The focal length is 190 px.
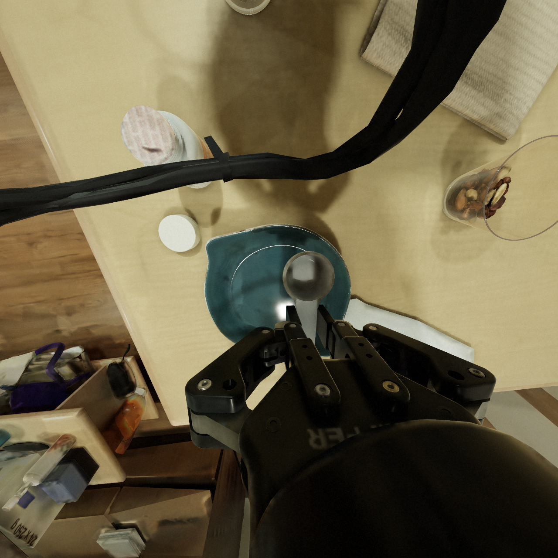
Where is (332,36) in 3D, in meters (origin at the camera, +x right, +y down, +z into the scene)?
(0.052, -0.236, 0.186)

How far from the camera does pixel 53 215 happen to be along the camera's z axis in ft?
3.109

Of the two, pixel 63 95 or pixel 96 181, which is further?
pixel 63 95

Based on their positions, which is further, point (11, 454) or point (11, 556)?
point (11, 454)

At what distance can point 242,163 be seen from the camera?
0.069 m

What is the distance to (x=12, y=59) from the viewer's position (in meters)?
0.186

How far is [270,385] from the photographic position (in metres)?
0.335

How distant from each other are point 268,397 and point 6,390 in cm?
182.7

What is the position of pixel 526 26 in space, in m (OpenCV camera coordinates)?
(0.233, -0.238, 0.179)

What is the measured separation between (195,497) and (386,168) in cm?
181.7

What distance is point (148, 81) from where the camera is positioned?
7.64 inches

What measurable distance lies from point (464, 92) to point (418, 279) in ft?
0.670

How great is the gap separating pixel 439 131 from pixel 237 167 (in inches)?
10.76

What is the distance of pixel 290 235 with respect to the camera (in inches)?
9.01

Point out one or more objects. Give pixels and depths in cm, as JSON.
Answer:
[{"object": "white bottle cap", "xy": [177, 234], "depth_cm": 22.9}, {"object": "measuring spoon", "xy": [305, 274], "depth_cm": 17.1}]

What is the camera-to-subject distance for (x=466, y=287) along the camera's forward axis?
0.916 ft

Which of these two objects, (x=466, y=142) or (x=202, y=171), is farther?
(x=466, y=142)

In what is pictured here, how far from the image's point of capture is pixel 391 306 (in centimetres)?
28.7
